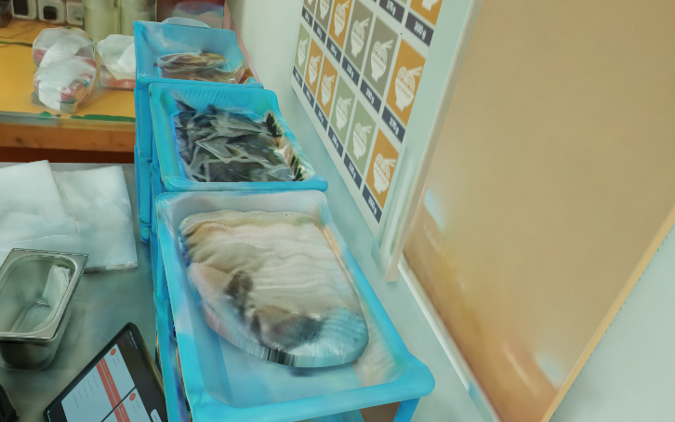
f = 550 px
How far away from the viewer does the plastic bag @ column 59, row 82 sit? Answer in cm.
136.5 centimetres.
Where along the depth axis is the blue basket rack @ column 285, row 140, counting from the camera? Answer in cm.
80.6 centimetres.
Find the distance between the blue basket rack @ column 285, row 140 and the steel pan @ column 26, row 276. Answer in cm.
43.7 centimetres.
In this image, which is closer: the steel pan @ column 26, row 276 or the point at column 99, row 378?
The point at column 99, row 378.
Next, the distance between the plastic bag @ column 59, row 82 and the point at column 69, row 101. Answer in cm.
5.0 centimetres.
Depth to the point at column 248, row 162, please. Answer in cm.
75.5 centimetres.
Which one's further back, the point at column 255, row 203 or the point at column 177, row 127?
The point at column 177, row 127.
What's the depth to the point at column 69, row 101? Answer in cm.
138.3 centimetres.
